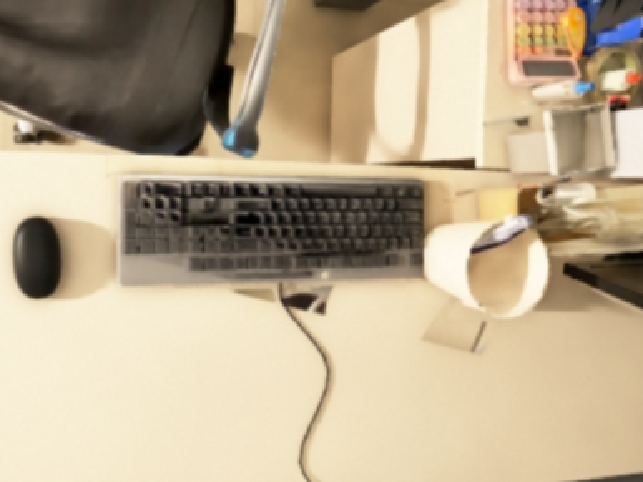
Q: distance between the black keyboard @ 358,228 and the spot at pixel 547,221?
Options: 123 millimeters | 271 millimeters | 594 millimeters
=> 271 millimeters
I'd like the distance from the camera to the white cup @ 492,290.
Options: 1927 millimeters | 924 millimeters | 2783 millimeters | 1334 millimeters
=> 924 millimeters
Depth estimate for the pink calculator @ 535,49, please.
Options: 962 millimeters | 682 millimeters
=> 962 millimeters
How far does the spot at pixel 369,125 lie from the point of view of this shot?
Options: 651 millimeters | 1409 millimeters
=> 1409 millimeters
